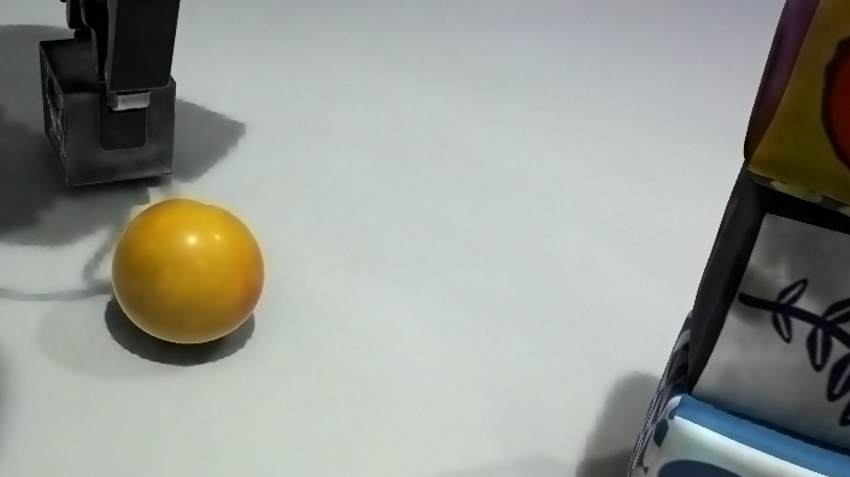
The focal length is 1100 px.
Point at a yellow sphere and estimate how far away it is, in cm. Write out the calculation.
Pixel: (177, 247)
Edges: (113, 251), (261, 292)
Apparent span = √((261 − 113)² + (292 − 251)²) = 154 px
Actual span ≈ 6.2 cm
Depth = focal length × actual span / apparent span = 1100 × 6.2 / 154 = 44.3 cm
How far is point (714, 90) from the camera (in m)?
0.752
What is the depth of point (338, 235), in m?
0.547
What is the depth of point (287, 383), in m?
0.454
